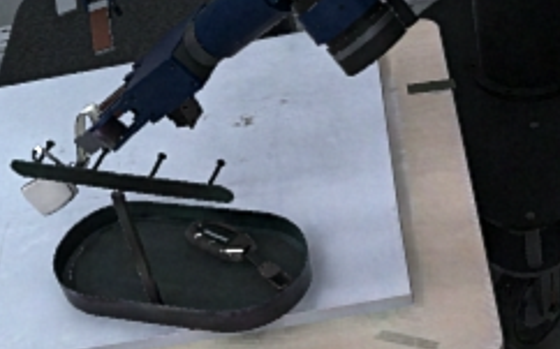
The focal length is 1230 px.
The spot at 487,135 and the dark key fob @ 225,236 sit about 0.6 metres from each other.
The distance from the camera to the dark key fob @ 225,236 is 1.4 metres.
The black holder @ 174,290 lies at roughly 1.4 metres from the camera.
Seen from the camera, the spot at 72,241 lies at a depth of 1.4 metres.
Along the camera's viewing axis, the spot at 487,135 is 1.8 metres out.
The Euclidean distance from the black holder @ 174,290 to the spot at 258,239 measures 0.1 metres.
Measured point to point, the spot at 431,86 and the spot at 436,253 are 0.3 metres apart.
In camera coordinates, the spot at 394,172 has a depth of 1.5 metres.
